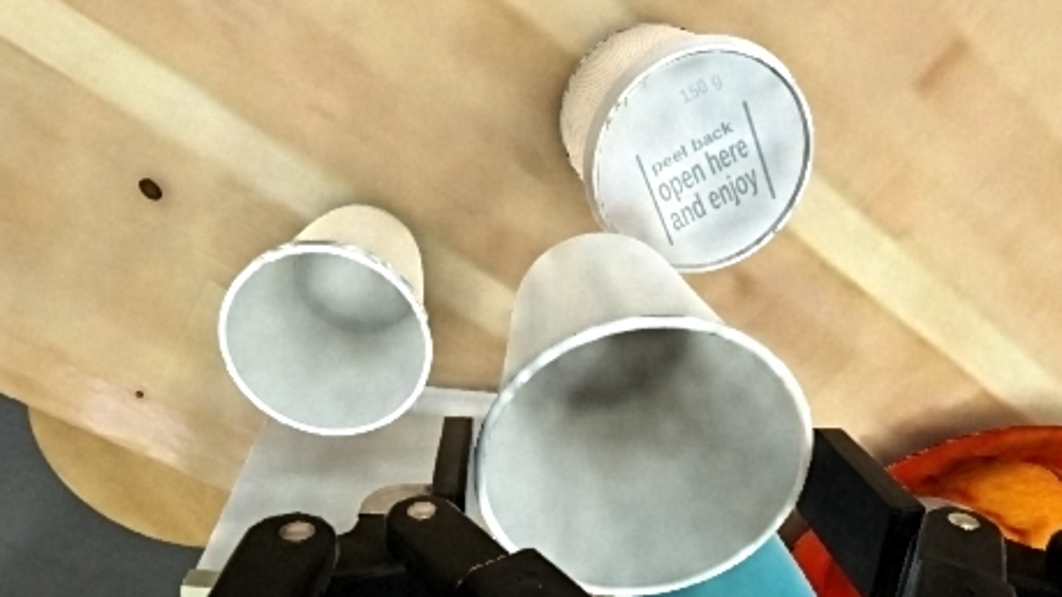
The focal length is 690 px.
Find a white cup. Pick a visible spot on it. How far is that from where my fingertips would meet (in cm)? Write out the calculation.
Where the fingertips would meet: at (634, 441), depth ~ 16.8 cm
White cup: at (600, 406), depth ~ 23.5 cm
Ahead = object depth - fingertip depth = 23.5 - 16.8 = 6.7 cm
Right of the fingertips ~ -0.1 cm
Down from the fingertips ~ -0.6 cm
Distance = sqrt(ahead**2 + right**2 + down**2) = sqrt(6.7**2 + (-0.1)**2 + (-0.6)**2) = 6.7 cm
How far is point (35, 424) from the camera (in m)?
0.745
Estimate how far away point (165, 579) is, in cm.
174.0
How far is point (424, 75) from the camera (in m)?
0.302
